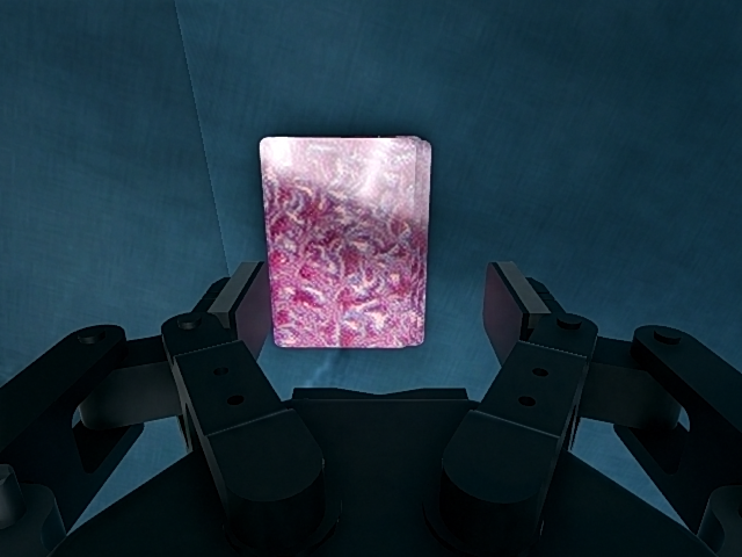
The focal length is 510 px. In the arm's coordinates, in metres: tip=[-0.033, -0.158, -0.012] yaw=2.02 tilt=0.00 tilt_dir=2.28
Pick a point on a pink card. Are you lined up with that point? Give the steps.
Pink card: pixel (417, 209)
Spot straight below the gripper: (375, 243)
Error right in the picture ≈ 0.016 m
Error up in the picture ≈ 0.012 m
Picture right, in the arm's axes = (cos(yaw), sin(yaw)) = (cos(2.02), sin(2.02)) = (-0.434, 0.901)
Picture up, in the arm's axes = (-sin(yaw), cos(yaw)) = (-0.901, -0.434)
Move = error right × picture right + error up × picture up = 0.016 × (-0.434, 0.901) + 0.012 × (-0.901, -0.434) = (-0.018, 0.009) m
Target = tip + move = (-0.033, -0.158) + (-0.018, 0.009) = (-0.051, -0.149) m
Distance to move = √((-0.018)² + 0.009²) = 0.02012 m
Lined up (within 0.02 m)? 0.02012 ≥ 0.02, so no
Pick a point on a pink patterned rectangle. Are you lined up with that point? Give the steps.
Pink patterned rectangle: pixel (351, 289)
Spot straight below the gripper: (375, 243)
Error right in the picture ≈ -0.010 m
Error up in the picture ≈ -0.020 m
Picture right, in the arm's axes = (cos(yaw), sin(yaw)) = (cos(2.02), sin(2.02)) = (-0.434, 0.901)
Picture up, in the arm's axes = (-sin(yaw), cos(yaw)) = (-0.901, -0.434)
Move = error right × picture right + error up × picture up = -0.010 × (-0.434, 0.901) + (-0.020) × (-0.901, -0.434) = (0.022, 0.000) m
Target = tip + move = (-0.033, -0.158) + (0.022, 0.000) = (-0.011, -0.158) m
Distance to move = √(0.022² + 0.000²) = 0.022 m
Lined up (within 0.02 m)? 0.022 ≥ 0.02, so no
